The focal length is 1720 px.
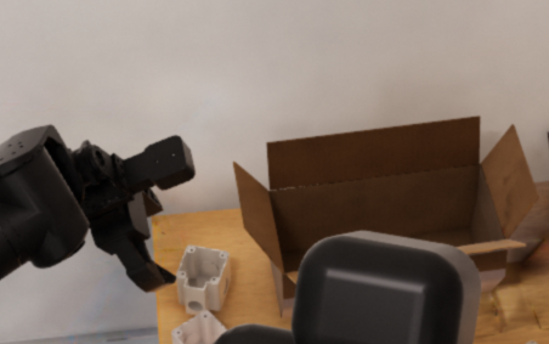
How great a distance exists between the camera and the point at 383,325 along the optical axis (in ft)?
4.817

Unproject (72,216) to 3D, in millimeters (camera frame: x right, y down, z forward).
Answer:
(-215, 48, 1822)

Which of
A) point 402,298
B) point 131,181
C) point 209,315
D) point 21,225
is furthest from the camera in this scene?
point 209,315

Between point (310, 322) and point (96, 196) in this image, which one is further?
point (96, 196)

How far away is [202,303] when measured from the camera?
2144 millimetres

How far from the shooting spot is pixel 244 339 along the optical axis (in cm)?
161.5

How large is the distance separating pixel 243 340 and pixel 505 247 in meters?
0.491

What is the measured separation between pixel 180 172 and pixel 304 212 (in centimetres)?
29.6

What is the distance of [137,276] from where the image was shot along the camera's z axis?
78.91 inches

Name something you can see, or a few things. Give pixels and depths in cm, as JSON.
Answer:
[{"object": "white junction box", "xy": [214, 271], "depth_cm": 219.8}]

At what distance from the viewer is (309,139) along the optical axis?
210.2 cm

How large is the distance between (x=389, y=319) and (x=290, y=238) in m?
0.749

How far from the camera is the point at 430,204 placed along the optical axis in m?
2.204

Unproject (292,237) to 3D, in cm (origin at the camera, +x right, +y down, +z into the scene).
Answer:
(2.3, 8.4, 221.0)

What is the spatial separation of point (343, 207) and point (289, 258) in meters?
0.103

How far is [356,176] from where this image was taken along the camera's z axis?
7.041ft

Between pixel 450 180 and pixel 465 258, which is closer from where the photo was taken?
pixel 465 258

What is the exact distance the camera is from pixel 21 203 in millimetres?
1798
